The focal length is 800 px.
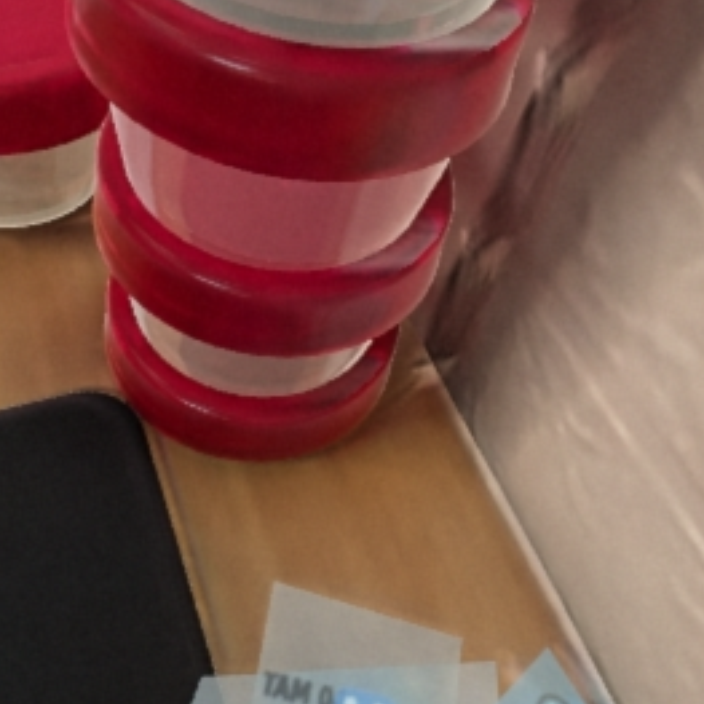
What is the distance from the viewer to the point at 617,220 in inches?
5.85

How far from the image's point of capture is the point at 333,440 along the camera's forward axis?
0.203 meters

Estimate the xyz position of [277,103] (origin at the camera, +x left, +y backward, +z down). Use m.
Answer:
(0.010, -0.107, -0.034)

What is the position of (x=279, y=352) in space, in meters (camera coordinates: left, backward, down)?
(0.015, -0.157, -0.001)

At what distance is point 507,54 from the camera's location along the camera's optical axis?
0.119 meters

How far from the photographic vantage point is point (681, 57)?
0.417ft

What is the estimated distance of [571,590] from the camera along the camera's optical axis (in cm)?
19.1

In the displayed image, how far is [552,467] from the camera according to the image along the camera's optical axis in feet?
0.609

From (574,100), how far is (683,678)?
11.3 cm

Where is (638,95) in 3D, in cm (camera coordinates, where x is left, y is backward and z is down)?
(-4.8, -13.7, -4.4)

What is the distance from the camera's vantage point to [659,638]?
6.55 inches

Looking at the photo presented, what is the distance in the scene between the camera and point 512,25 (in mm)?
118

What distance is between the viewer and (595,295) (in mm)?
159
